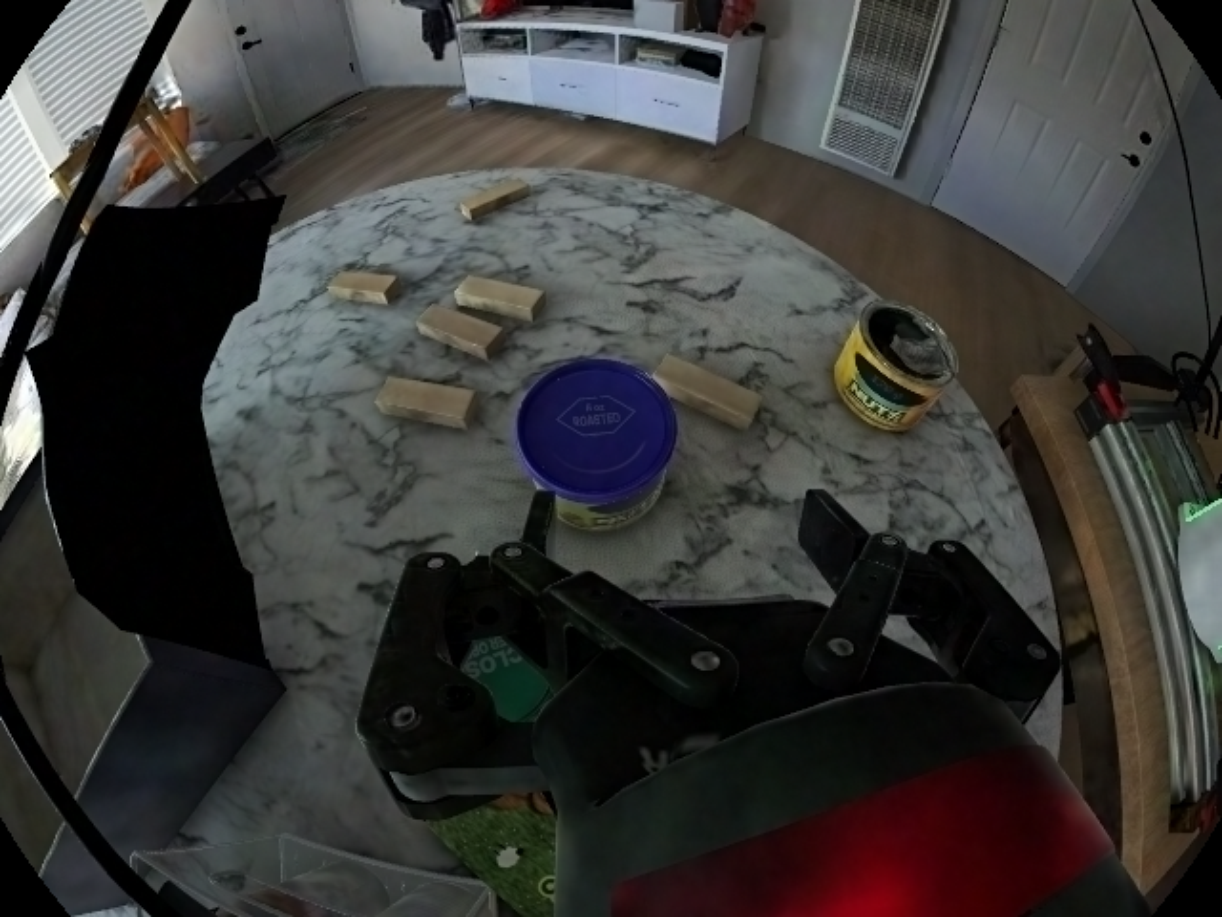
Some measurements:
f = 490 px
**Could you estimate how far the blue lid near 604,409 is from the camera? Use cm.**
26.3cm, roughly.

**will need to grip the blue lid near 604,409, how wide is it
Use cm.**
Roughly 8.6cm.

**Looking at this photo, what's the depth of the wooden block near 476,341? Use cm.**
The depth is 35.4cm.

